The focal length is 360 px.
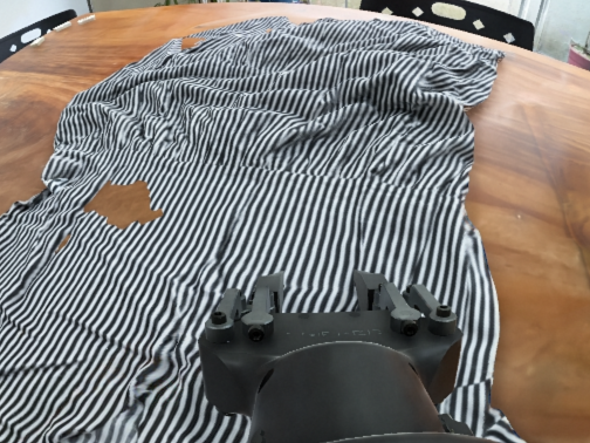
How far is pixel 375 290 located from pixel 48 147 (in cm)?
41.0

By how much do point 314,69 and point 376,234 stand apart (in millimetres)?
214

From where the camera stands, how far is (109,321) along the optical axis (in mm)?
223

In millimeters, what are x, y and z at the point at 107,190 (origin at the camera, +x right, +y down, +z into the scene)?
(-178, -28, 311)

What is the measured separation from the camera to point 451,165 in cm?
29.6

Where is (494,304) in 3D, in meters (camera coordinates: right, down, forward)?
(0.128, 0.055, 0.206)

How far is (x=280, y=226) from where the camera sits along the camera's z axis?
27.7cm

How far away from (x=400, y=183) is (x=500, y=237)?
0.096m

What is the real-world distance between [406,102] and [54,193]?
0.364m

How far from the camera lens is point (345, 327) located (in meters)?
0.126

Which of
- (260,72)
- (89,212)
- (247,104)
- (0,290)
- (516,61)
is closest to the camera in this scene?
(0,290)

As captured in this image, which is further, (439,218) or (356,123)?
(356,123)

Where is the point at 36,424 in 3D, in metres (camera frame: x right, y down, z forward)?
(-0.170, 0.137, 0.171)

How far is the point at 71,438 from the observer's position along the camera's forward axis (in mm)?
168

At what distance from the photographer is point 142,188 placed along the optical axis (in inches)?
12.27

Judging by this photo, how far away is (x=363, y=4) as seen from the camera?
0.783 metres

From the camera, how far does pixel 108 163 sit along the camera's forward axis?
0.331 m

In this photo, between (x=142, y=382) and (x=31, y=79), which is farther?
(x=31, y=79)

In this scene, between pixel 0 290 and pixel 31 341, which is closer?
pixel 31 341

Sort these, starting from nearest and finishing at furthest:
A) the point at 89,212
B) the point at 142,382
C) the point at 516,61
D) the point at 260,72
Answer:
the point at 142,382 < the point at 89,212 < the point at 260,72 < the point at 516,61

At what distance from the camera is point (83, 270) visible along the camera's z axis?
0.252 metres

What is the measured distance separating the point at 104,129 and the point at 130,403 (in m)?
0.301

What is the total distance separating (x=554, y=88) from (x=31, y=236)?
715 millimetres
